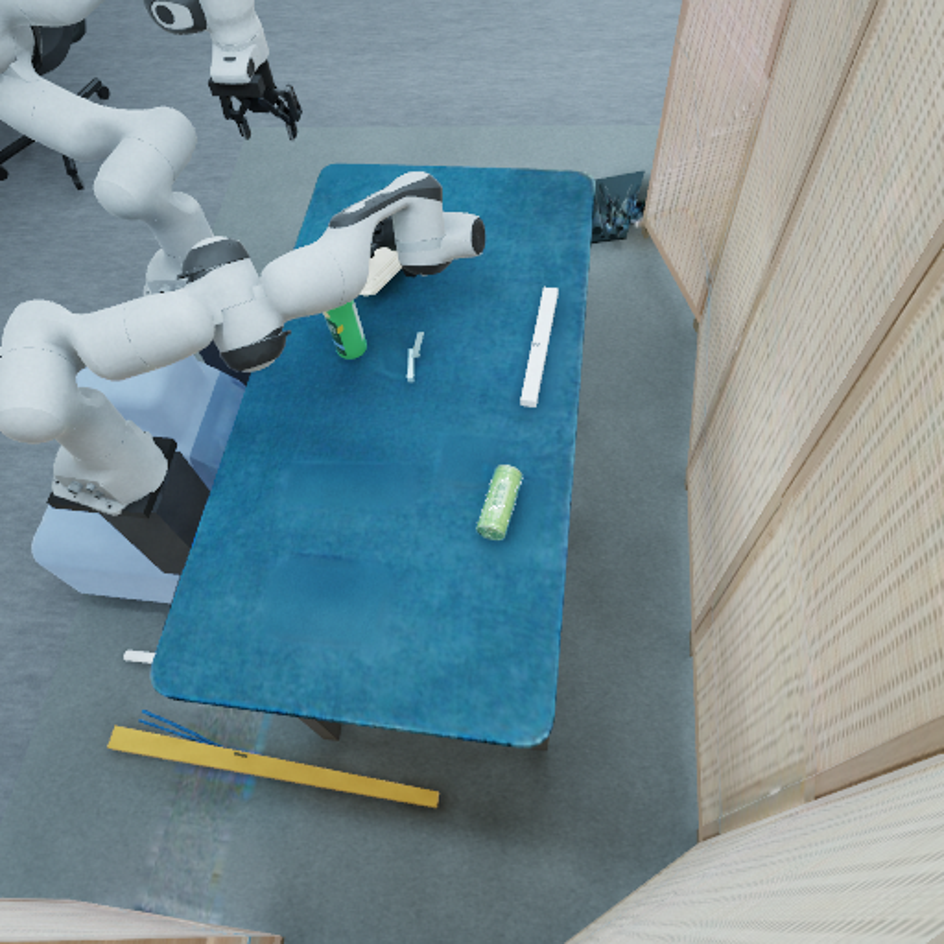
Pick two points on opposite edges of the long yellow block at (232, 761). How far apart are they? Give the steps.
Real span ≈ 84.9 cm
Edge pixels: (110, 736), (436, 803)
Span in the image = √((436 - 110)² + (803 - 736)²) = 333 px
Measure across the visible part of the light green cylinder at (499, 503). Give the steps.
Real span ≈ 14.0 cm
Edge pixels: (488, 538), (511, 466)
Span in the image = √((511 - 488)² + (538 - 466)²) = 76 px
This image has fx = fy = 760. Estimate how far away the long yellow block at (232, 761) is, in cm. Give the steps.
Distance from the camera = focal length · real span / span in the image = 760 · 84.9 / 333 = 193.8 cm
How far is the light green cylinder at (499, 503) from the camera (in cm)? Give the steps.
Distance from the camera = focal length · real span / span in the image = 760 · 14.0 / 76 = 140.0 cm
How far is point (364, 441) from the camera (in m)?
1.531
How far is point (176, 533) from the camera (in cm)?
156.7
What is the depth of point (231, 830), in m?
1.835
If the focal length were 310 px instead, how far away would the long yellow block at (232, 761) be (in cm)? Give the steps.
Distance from the camera = focal length · real span / span in the image = 310 · 84.9 / 333 = 79.0 cm
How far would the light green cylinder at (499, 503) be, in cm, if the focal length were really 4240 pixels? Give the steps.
Distance from the camera = focal length · real span / span in the image = 4240 · 14.0 / 76 = 781.1 cm
